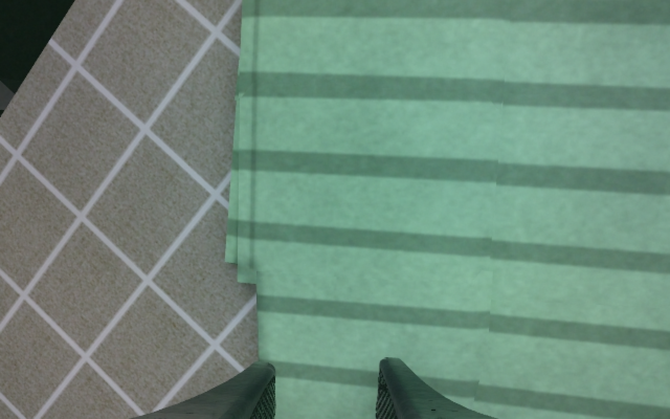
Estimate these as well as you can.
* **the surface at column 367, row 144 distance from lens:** 0.168 meters
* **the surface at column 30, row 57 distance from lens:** 0.580 meters
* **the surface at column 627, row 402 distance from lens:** 0.165 meters
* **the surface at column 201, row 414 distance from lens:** 0.090 meters
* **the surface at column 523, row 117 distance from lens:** 0.160 meters
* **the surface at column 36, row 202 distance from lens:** 0.209 meters
